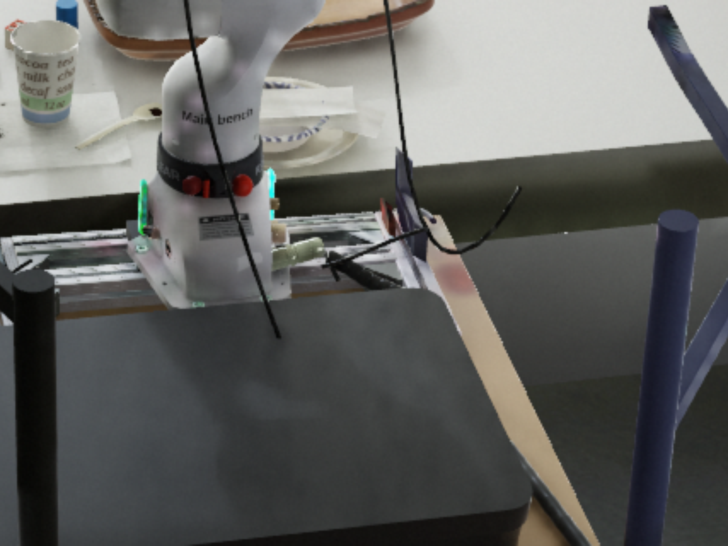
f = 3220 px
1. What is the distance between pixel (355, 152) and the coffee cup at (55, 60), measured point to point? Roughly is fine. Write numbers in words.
thirty-nine centimetres
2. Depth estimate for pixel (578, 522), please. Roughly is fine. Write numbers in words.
three hundred thirty-eight centimetres
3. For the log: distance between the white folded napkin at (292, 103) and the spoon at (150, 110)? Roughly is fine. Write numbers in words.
eighteen centimetres
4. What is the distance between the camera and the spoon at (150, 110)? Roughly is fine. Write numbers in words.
four hundred eight centimetres
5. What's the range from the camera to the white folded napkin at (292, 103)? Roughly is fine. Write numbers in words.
four hundred four centimetres
